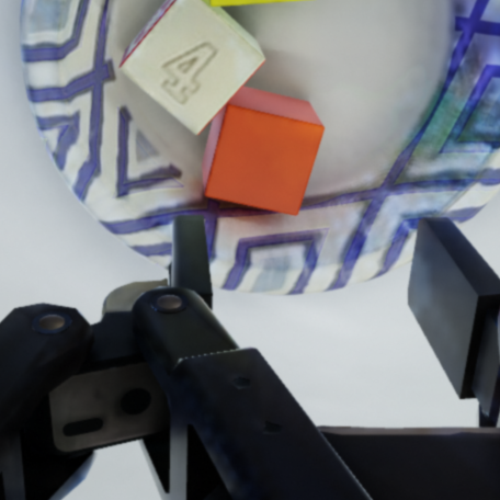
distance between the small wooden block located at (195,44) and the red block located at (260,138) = 33 mm
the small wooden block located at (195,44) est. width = 34 mm
